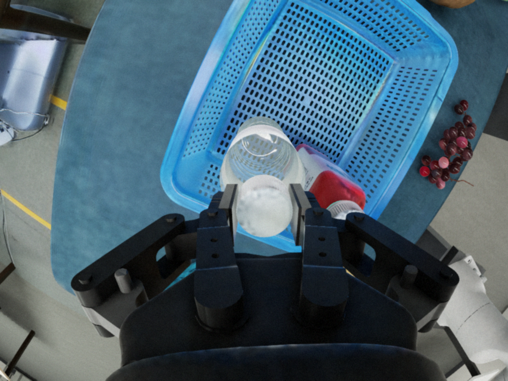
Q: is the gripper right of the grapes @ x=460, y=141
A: nope
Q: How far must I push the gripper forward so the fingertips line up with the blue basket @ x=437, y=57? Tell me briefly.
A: About 0.145 m along the axis.
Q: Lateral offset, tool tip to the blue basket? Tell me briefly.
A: Estimate: 0.229 m to the right.
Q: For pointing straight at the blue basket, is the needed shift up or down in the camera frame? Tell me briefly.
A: Camera frame says up.
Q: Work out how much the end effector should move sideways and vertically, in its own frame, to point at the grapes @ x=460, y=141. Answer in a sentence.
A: The gripper should go 0.309 m to the right and 0.024 m up.
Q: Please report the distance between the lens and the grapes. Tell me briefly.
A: Its depth is about 0.292 m.
